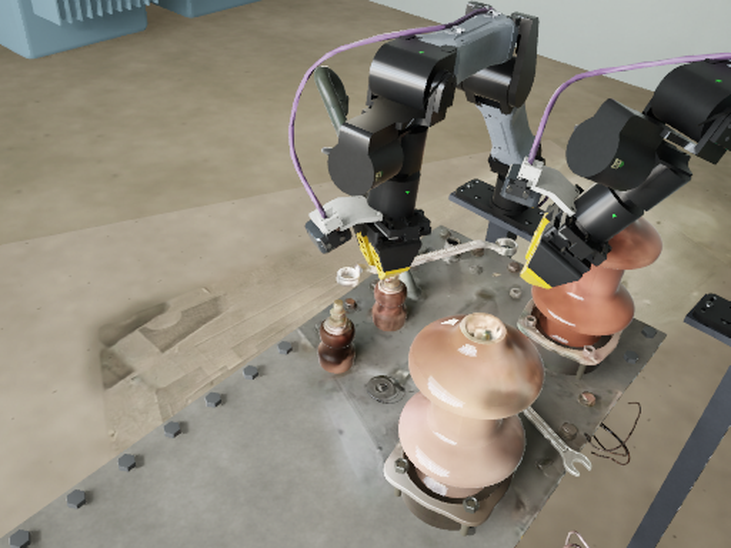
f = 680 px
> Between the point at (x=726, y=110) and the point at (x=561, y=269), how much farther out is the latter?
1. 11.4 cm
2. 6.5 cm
1. 11.4 cm
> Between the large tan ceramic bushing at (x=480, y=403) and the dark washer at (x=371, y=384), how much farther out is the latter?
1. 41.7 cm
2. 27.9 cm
2. 27.9 cm
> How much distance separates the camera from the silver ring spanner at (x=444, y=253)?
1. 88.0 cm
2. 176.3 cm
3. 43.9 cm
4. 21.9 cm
1. 88.0 cm
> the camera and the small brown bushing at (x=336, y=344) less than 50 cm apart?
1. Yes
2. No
2. No
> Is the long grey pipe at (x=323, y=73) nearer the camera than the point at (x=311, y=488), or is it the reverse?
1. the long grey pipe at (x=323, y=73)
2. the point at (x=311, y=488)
2. the point at (x=311, y=488)
